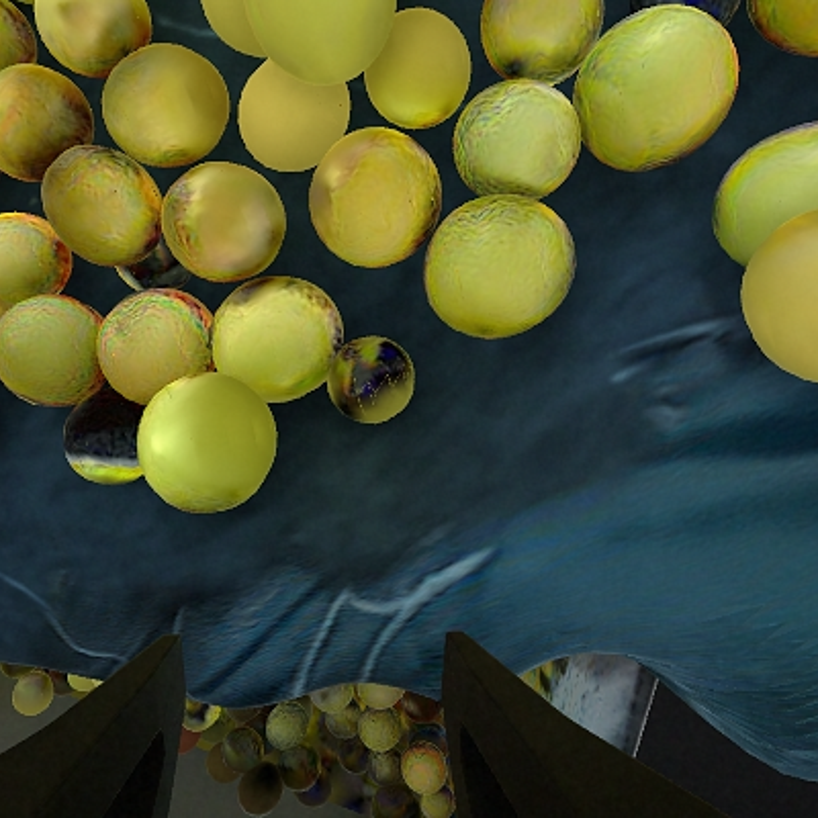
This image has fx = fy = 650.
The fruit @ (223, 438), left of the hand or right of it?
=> left
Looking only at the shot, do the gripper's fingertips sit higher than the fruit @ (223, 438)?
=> no
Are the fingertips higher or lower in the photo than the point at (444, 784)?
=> higher
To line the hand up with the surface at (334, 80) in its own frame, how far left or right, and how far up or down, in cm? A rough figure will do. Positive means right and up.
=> [1, 10]
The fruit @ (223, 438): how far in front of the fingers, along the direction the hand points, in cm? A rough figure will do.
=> 6
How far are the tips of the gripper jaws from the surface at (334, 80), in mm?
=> 131
